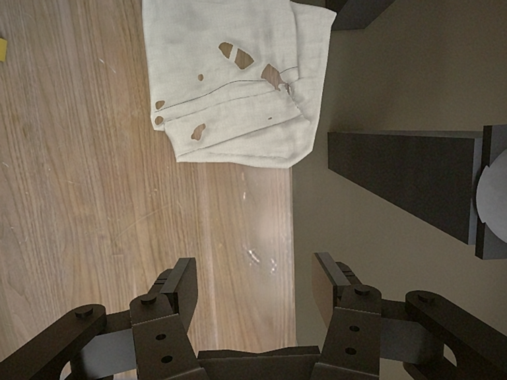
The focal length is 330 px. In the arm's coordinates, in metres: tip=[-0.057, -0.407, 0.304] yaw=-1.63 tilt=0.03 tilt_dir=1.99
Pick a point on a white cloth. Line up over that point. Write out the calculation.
White cloth: pixel (183, 40)
Where the gripper would land: (255, 182)
Error right in the image ~ -0.077 m
Error up in the image ~ 0.172 m
Image right, in the arm's axes = (cos(yaw), sin(yaw)) = (cos(-1.63), sin(-1.63)) = (-0.059, -0.998)
Image up, in the arm's axes = (-sin(yaw), cos(yaw)) = (0.998, -0.059)
Move = error right * image right + error up * image up = -0.077 * (-0.059, -0.998) + 0.172 * (0.998, -0.059) = (0.176, 0.067) m
New position = tip + move = (-0.057, -0.407) + (0.176, 0.067) = (0.119, -0.340) m
Length of the move = sqrt(0.176**2 + 0.067**2) = 0.188 m
Already lined up (within 0.02 m)? 0.188 >= 0.02, so no
